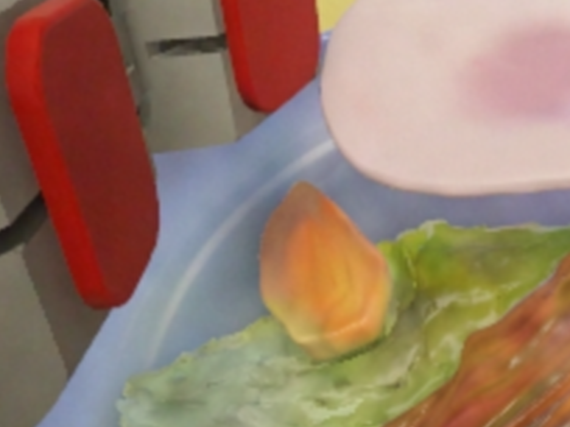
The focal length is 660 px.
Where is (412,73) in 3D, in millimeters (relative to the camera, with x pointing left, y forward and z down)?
(-28, 143, -31)

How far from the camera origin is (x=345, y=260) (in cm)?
16.8

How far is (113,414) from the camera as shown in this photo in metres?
0.182

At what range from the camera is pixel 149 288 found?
19.4 cm

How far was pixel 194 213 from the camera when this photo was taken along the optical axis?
201 mm

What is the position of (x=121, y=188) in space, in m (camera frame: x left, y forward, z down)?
(0.016, 0.081, -0.003)

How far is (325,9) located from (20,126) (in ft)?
0.647

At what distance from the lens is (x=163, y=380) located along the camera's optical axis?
175mm

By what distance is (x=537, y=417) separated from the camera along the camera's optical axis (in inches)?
4.79

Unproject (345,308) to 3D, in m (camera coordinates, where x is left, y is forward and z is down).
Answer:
(-0.015, 0.159, 0.022)

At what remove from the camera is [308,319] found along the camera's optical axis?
160 millimetres

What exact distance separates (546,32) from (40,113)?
11.2 cm

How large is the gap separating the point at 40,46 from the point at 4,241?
17 mm

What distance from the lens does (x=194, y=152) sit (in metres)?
0.194

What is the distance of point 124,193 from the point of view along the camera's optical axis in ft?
0.269
